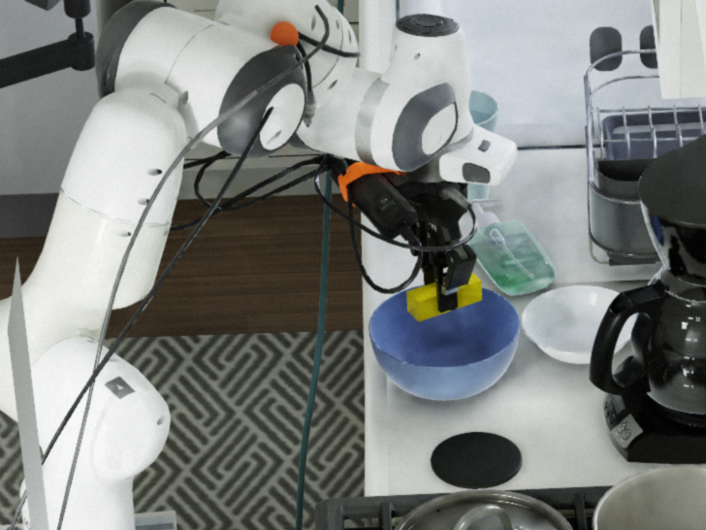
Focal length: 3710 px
depth of point (112, 65):
3.56 m
distance from the yellow block at (416, 308) to the stove grate at (333, 518):
0.30 m
the dish rack at (614, 215) camera distance:
4.26 m
the yellow block at (416, 308) depth:
4.11 m
the stove grate at (333, 518) camera depth:
3.93 m
closest to lens, point (159, 246) or point (596, 261):
point (159, 246)
point (107, 242) distance to camera:
3.50 m
the dish rack at (614, 215) ↔ point (181, 0) distance:
1.81 m
